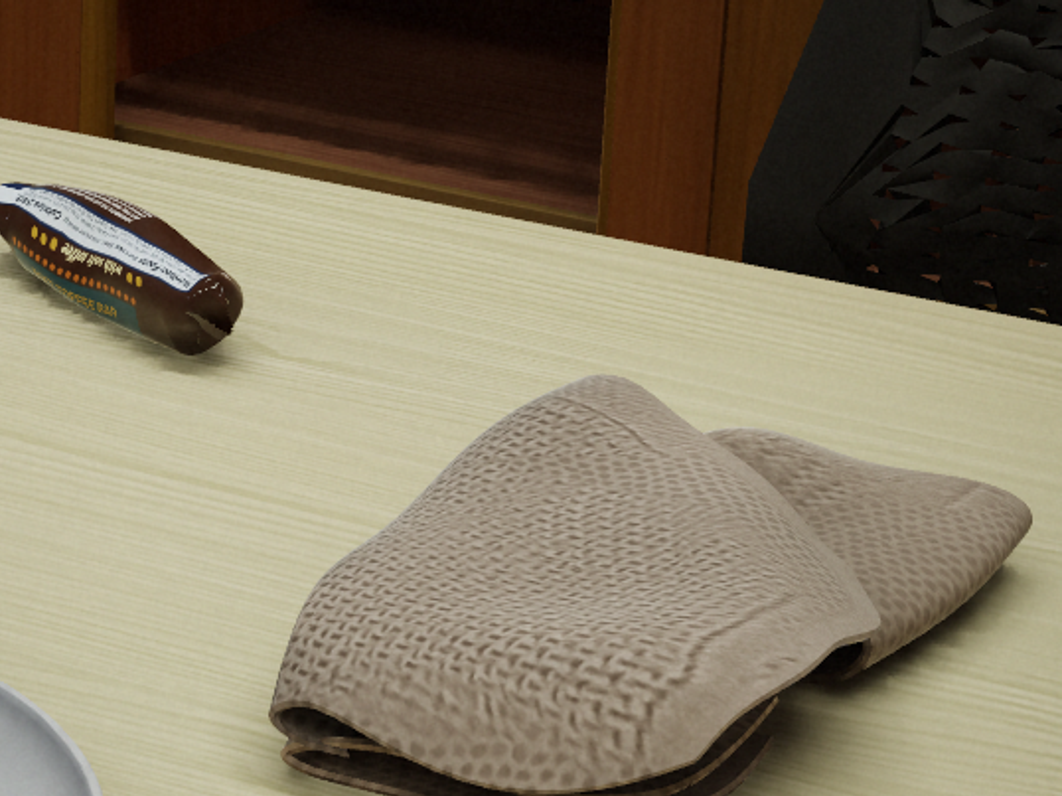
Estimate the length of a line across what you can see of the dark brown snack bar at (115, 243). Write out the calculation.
Physical size ≈ 3.5 cm
Edges: (83, 308), (135, 205)
Size in pixels = √((135 - 83)² + (308 - 205)²) = 115 px
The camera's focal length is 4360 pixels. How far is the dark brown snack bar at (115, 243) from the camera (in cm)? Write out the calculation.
Depth = focal length · physical size / size in pixels = 4360 · 3.5 / 115 = 132.7 cm
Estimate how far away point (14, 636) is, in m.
1.04
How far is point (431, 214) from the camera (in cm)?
139.6
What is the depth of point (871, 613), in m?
1.00
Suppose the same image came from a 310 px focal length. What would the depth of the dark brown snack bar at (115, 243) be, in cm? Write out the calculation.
Depth = focal length · physical size / size in pixels = 310 · 3.5 / 115 = 9.4 cm
